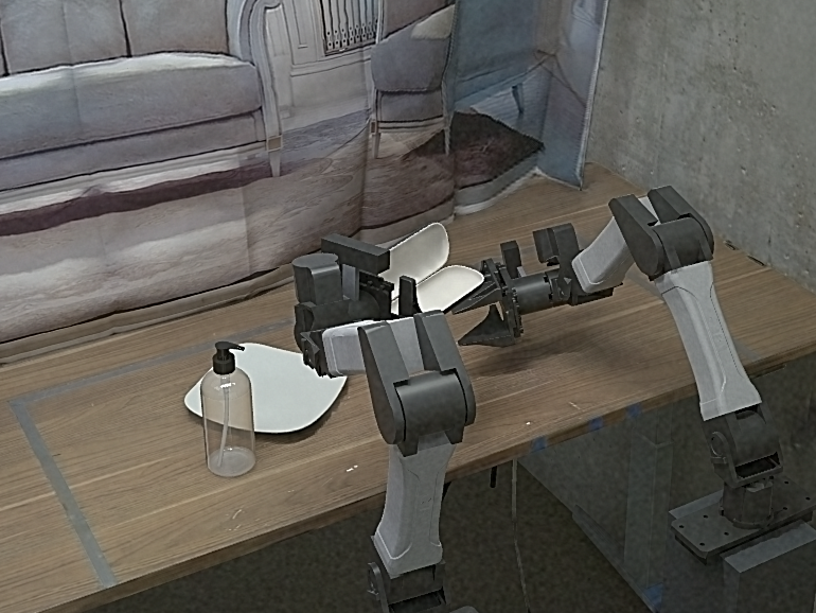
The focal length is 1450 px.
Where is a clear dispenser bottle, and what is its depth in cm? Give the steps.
Position in the image: (219, 431)
Edges: (203, 424), (253, 420)
Size in pixels = sqrt((253 - 203)^2 + (424 - 420)^2) = 50 px
Real size: about 6.8 cm
Depth = focal length * real size / size in pixels = 1450 * 6.8 / 50 = 197.2 cm
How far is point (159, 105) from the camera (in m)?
2.291
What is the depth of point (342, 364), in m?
1.646
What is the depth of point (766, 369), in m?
2.280
